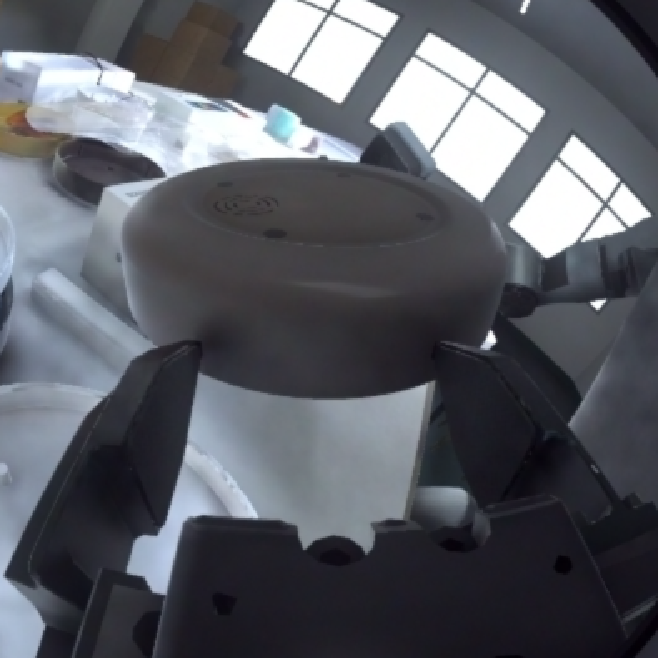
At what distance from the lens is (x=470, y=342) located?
12.4 centimetres

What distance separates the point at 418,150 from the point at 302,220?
167mm

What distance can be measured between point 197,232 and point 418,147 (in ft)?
0.674

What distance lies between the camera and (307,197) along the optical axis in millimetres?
159

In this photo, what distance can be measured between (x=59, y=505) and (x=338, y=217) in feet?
0.423

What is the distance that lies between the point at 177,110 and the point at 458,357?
0.835 metres

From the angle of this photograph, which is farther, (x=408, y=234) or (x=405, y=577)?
(x=408, y=234)

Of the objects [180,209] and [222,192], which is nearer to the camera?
[180,209]

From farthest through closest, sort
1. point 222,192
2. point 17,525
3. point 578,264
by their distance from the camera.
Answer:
1. point 578,264
2. point 222,192
3. point 17,525

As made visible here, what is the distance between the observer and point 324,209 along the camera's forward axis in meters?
0.148

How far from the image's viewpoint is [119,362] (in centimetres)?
26.1

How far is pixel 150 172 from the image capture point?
1.713 ft

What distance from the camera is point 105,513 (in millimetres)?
53

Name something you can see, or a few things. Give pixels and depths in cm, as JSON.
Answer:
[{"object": "dark brown disc", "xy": [232, 265], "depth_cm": 9.9}, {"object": "small white bar", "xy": [72, 310], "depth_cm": 24.9}]

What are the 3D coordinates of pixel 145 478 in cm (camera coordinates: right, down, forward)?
(-3.2, 2.8, 6.0)

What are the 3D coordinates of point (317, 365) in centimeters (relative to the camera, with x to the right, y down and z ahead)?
(-0.3, 1.0, 10.3)

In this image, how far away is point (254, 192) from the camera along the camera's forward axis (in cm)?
16.0

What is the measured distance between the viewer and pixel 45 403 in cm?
14.2
